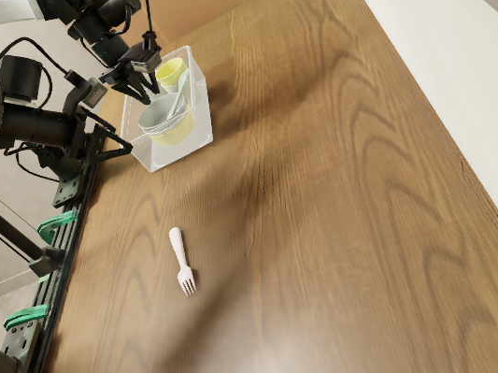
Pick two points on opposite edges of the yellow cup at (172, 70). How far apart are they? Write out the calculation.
Real size ≈ 7.3 cm
Edges: (158, 81), (184, 63)
Size in pixels = √((184 − 158)² + (81 − 63)²) = 32 px
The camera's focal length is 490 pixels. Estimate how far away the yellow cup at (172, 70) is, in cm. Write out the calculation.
Depth = focal length × real size ÷ size in pixels = 490 × 7.3 ÷ 32 = 111.8 cm
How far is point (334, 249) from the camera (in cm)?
70.3
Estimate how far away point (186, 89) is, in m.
1.149
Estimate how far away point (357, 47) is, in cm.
103.3
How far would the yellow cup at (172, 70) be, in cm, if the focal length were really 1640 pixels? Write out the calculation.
Depth = focal length × real size ÷ size in pixels = 1640 × 7.3 ÷ 32 = 374.1 cm
